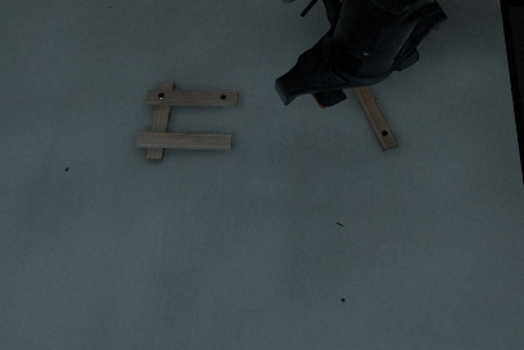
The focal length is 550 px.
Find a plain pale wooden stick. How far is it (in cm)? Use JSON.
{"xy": [215, 142], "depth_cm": 62.4}
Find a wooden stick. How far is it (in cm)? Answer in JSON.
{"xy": [167, 97], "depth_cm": 65.5}
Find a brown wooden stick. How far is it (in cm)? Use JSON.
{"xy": [364, 101], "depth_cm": 63.1}
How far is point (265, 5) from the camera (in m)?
0.733
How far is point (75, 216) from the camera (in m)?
0.606
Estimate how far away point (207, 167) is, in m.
0.619
